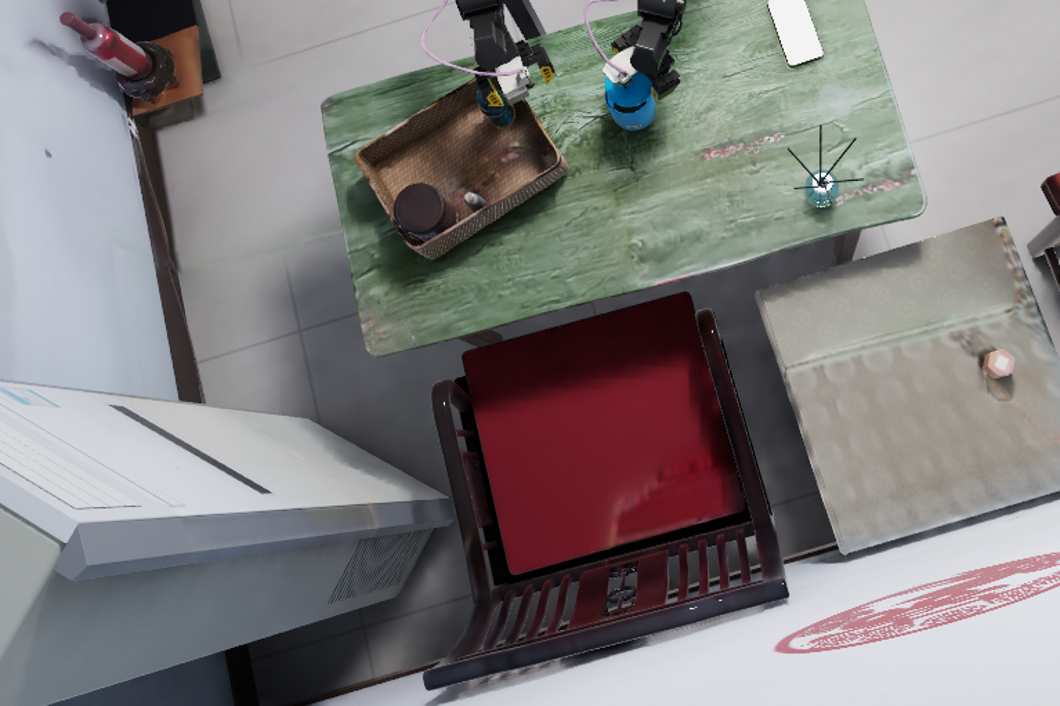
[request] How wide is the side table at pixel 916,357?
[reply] 0.56 meters
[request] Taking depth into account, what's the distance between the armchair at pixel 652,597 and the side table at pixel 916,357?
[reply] 0.75 meters
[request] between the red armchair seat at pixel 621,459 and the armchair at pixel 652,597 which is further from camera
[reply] the red armchair seat
